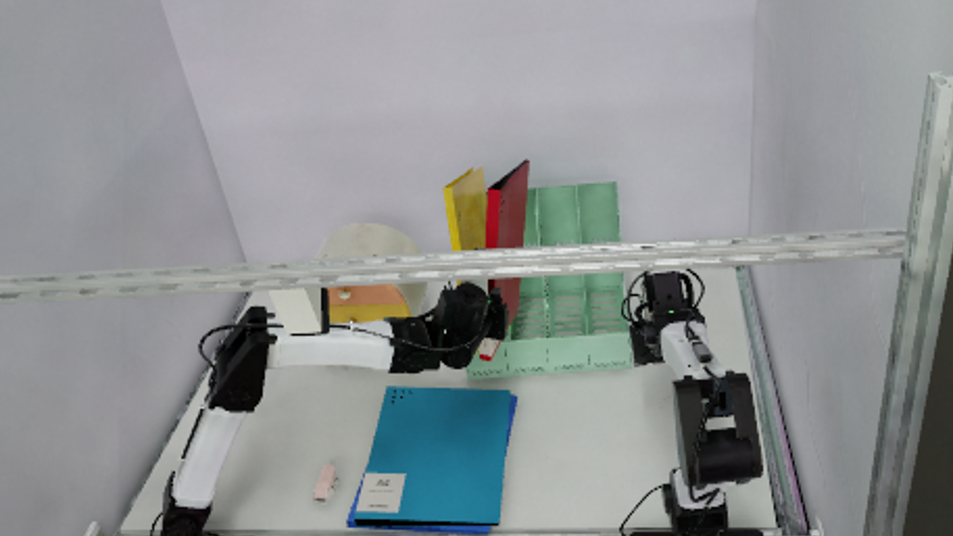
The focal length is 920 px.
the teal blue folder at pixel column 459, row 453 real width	0.24 m.
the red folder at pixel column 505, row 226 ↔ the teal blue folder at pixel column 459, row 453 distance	0.41 m.
